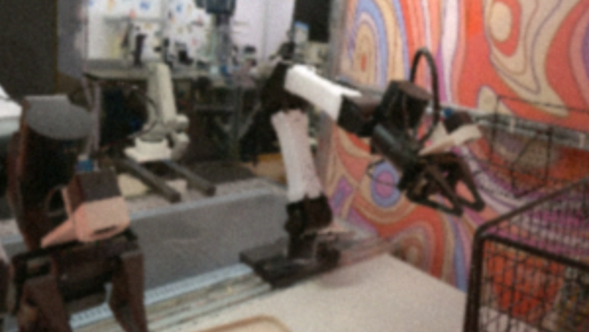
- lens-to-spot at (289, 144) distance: 105.7 centimetres
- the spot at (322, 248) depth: 113.5 centimetres
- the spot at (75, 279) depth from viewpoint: 40.8 centimetres
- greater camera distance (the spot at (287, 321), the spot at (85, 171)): the spot at (287, 321)
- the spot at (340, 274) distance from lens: 112.0 centimetres
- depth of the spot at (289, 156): 106.1 centimetres
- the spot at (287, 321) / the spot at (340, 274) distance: 22.5 centimetres
